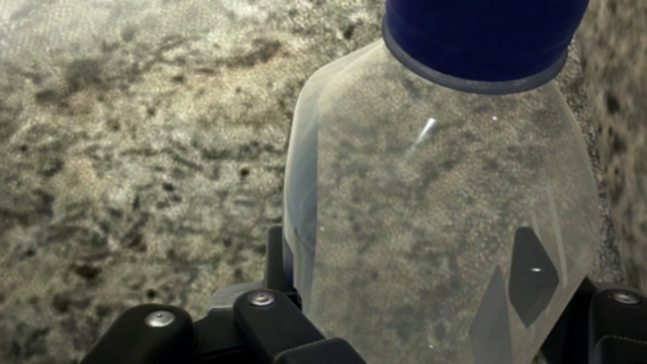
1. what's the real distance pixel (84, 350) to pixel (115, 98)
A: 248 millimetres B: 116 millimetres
B
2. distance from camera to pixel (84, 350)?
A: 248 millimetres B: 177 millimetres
A
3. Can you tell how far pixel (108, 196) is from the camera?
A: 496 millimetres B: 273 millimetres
B
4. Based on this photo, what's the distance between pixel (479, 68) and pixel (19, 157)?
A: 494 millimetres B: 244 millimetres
B
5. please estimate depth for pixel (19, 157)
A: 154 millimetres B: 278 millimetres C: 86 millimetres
B
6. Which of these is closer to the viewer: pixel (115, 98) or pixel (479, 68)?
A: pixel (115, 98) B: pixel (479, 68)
B
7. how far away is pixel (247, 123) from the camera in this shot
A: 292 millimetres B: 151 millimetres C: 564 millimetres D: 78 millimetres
A
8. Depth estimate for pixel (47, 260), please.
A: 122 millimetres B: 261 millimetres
B
